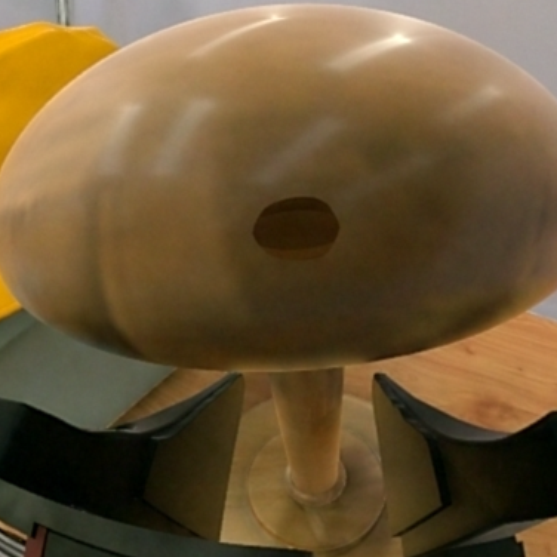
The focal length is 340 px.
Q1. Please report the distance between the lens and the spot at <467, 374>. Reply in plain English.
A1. The camera is 27.6 centimetres from the spot at <467, 374>.

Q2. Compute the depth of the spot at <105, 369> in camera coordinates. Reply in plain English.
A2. 20.4 centimetres or so.

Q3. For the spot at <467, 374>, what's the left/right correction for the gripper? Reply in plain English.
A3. 13.4 centimetres to the right or so.

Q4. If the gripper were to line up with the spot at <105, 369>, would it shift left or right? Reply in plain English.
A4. From what I can see, left.

